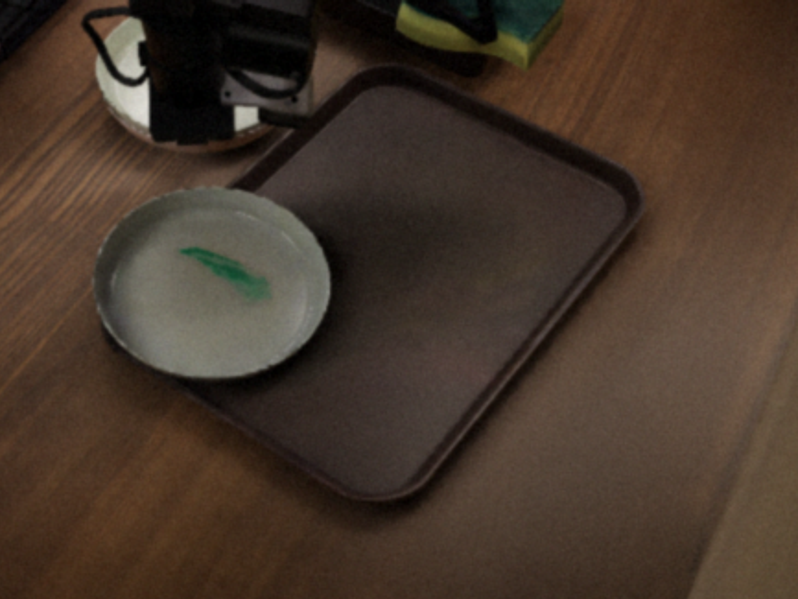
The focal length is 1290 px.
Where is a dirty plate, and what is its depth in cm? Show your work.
Location: (161, 286)
Opposite edges: (92, 283), (329, 283)
Apparent span = 329 - 92 = 237 px
Real span ≈ 18.5 cm
Depth = focal length * real span / apparent span = 1290 * 18.5 / 237 = 100.7 cm
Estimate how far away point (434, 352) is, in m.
1.001
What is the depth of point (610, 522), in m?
0.913
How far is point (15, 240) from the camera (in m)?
1.075
